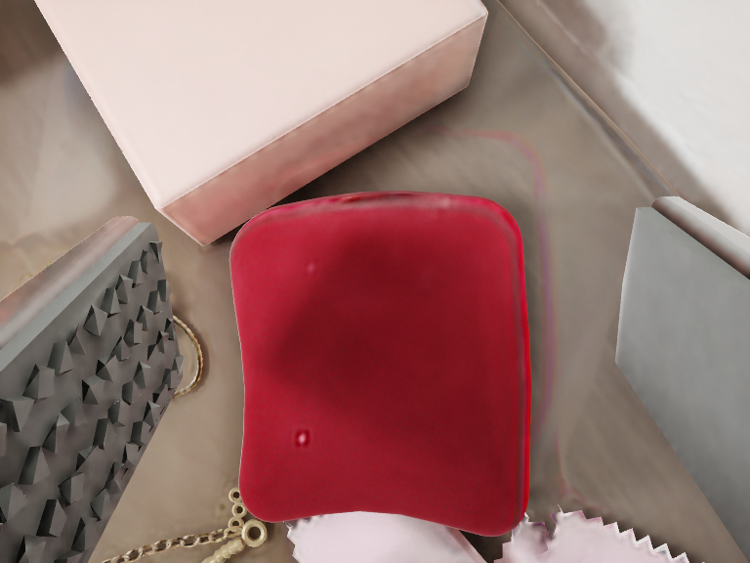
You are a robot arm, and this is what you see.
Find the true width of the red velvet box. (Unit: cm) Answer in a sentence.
To grasp the red velvet box, the gripper must open about 5.0 cm.
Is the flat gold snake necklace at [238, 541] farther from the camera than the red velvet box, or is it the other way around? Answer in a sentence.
Of the flat gold snake necklace at [238, 541] and the red velvet box, the one sitting further away is the flat gold snake necklace.
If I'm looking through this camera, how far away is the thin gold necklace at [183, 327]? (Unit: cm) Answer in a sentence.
The thin gold necklace at [183, 327] is at a depth of 14.0 cm.
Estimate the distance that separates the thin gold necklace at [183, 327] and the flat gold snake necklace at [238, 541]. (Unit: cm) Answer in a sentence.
The 3D distance between the thin gold necklace at [183, 327] and the flat gold snake necklace at [238, 541] comes to 4.7 cm.
